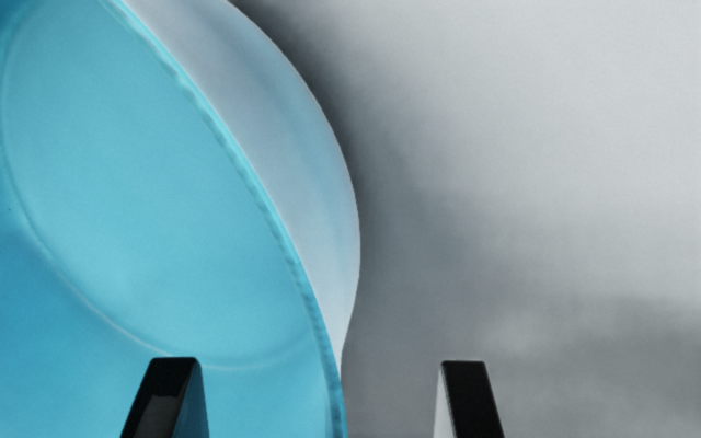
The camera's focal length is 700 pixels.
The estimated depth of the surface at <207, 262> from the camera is 0.20m.
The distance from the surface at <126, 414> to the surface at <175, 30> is 0.14m.
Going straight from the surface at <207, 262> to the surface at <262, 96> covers 0.08m.
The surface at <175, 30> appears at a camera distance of 0.11m.
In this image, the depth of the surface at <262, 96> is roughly 0.13m.
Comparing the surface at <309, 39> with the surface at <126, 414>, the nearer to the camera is the surface at <309, 39>.
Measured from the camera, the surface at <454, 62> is 0.15m away.
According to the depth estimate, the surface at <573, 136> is 0.14m from the camera.
